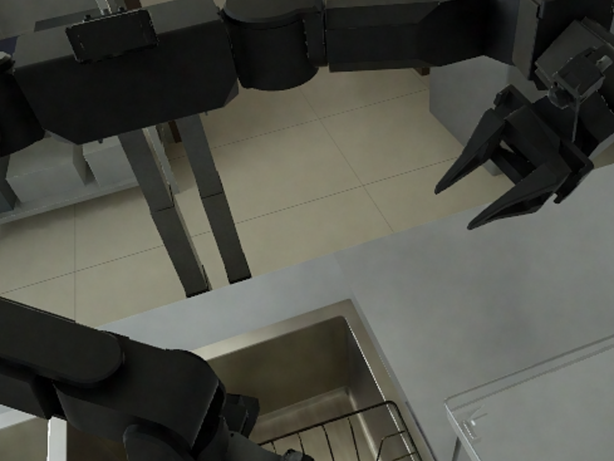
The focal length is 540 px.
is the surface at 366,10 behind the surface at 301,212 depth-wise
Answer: no
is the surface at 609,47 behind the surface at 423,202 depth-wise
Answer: no
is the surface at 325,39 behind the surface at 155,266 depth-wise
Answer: no
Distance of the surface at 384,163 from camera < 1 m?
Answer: no
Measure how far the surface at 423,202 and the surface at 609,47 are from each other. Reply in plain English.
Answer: The real-world distance between the surface at 423,202 and the surface at 609,47 is approximately 1.71 m.
